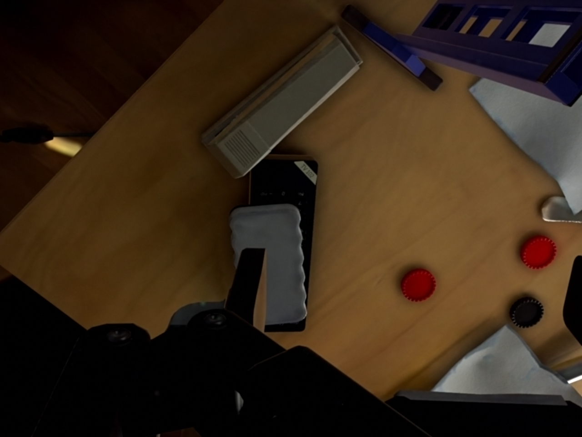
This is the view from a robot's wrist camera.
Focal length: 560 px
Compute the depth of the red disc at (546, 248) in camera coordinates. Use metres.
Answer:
Depth: 0.52 metres.
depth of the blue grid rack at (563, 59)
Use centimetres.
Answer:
Close to 22 centimetres.
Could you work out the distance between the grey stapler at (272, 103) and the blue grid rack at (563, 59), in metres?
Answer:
The distance is about 0.23 metres.
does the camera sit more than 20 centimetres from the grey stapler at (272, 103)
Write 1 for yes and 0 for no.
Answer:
1
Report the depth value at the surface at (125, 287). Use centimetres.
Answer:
Its depth is about 50 centimetres.
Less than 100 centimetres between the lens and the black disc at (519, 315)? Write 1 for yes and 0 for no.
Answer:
1
